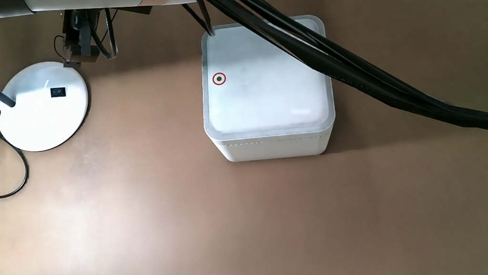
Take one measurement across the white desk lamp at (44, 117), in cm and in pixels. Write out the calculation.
True size ~ 13.7 cm
Edge pixels: (44, 62), (44, 150)
Size in pixels = 150 - 62 = 88 px
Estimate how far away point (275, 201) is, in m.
0.60
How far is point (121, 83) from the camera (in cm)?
68.4
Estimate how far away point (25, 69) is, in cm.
68.9
